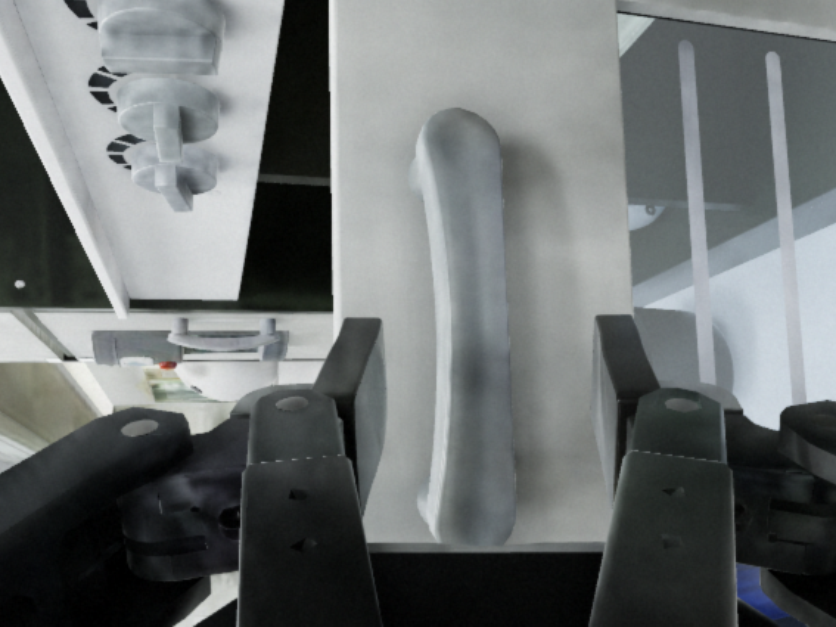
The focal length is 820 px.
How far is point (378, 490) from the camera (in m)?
0.195
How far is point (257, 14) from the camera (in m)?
0.303
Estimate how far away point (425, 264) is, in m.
0.206
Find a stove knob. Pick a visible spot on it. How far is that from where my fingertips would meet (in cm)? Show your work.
Where the fingertips would meet: at (489, 363), depth ≈ 16.1 cm
Stove knob: at (180, 101), depth ≈ 34.5 cm
Forward = object depth - fingertip depth = 34.5 - 16.1 = 18.4 cm
Right of the fingertips ≈ -12.9 cm
Down from the fingertips ≈ -9.7 cm
Total distance = √(forward² + right² + down²) = √(18.4² + (-12.9)² + (-9.7)²) = 24.5 cm
